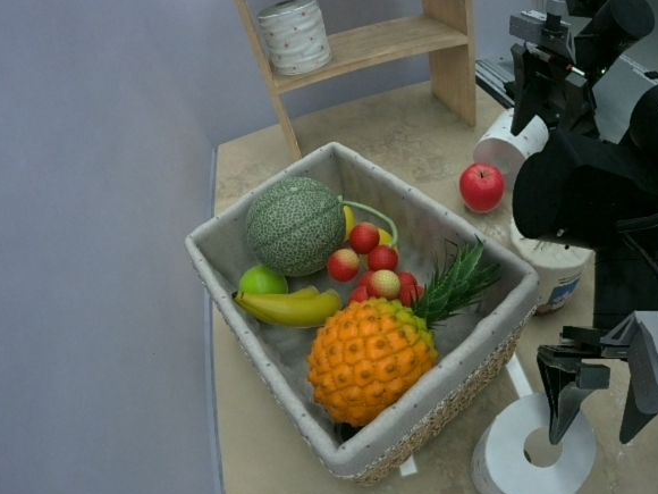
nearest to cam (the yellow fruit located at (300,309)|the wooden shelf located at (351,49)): The yellow fruit
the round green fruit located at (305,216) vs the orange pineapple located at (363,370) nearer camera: The orange pineapple
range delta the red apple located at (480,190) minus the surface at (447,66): -7.4 inches
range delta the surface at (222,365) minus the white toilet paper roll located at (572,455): 11.2 inches
